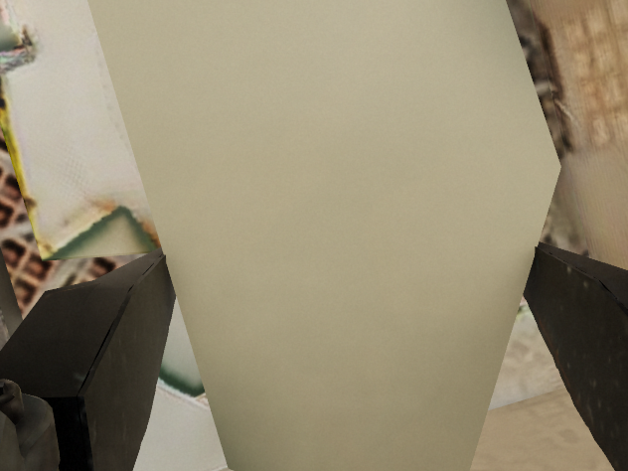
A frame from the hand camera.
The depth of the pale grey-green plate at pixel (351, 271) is 4.8 inches.
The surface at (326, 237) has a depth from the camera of 4.8 inches.
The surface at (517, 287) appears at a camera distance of 4.9 inches.
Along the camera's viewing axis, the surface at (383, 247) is 4.8 inches out.
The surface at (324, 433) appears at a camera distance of 5.0 inches.
